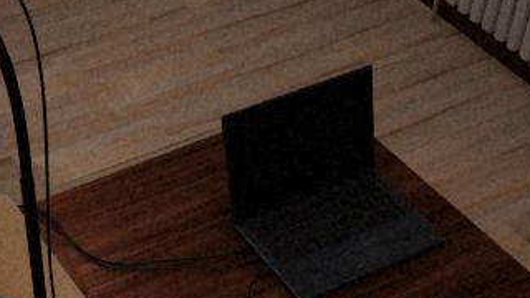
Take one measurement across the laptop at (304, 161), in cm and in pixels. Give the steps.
Actual size: about 35.5 cm
Endpoints: (277, 96), (356, 283)
Size in pixels = sqrt((356 - 277)^2 + (283 - 96)^2) = 203 px
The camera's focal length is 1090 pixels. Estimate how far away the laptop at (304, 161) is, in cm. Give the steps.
Depth = focal length * actual size / size in pixels = 1090 * 35.5 / 203 = 190.6 cm
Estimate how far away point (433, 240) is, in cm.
197.0
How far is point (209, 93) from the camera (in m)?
3.523
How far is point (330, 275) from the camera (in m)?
1.906
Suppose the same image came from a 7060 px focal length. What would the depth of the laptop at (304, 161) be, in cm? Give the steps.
Depth = focal length * actual size / size in pixels = 7060 * 35.5 / 203 = 1234.6 cm
